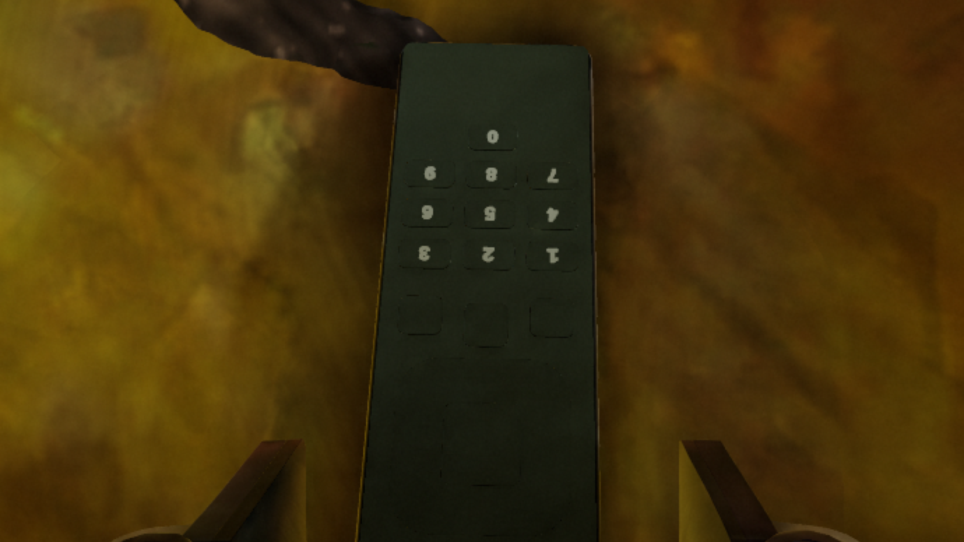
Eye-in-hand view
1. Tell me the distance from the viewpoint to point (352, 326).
0.207 metres
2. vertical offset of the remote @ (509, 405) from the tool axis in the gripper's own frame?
Up 0.010 metres
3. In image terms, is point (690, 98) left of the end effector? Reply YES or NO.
NO
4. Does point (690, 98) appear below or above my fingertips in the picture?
Above
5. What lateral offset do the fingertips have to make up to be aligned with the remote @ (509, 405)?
Right 0.003 metres
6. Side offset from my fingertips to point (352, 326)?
Left 0.036 metres
